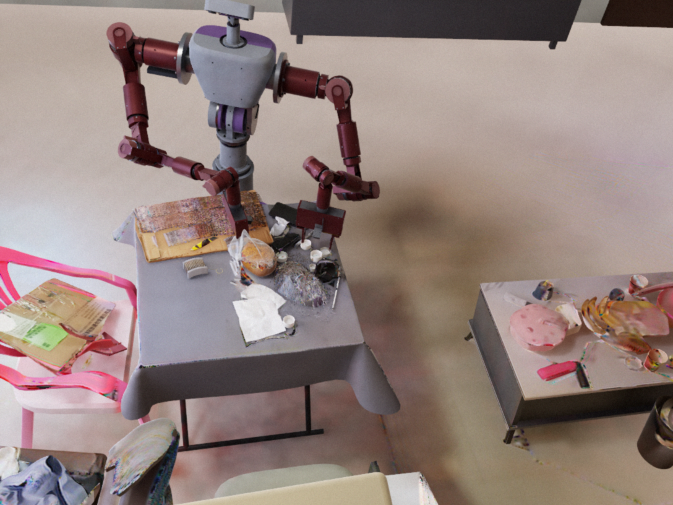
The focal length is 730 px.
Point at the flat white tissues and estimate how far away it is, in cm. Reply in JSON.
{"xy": [258, 289], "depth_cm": 251.4}
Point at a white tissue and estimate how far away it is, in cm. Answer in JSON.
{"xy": [260, 316], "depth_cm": 244.2}
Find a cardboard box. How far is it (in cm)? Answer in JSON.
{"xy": [33, 320], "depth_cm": 243.4}
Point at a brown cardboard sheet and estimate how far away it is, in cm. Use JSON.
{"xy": [157, 249], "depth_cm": 255.0}
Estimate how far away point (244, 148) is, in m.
2.797
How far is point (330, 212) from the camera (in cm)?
250.4
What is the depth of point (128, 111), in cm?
252.6
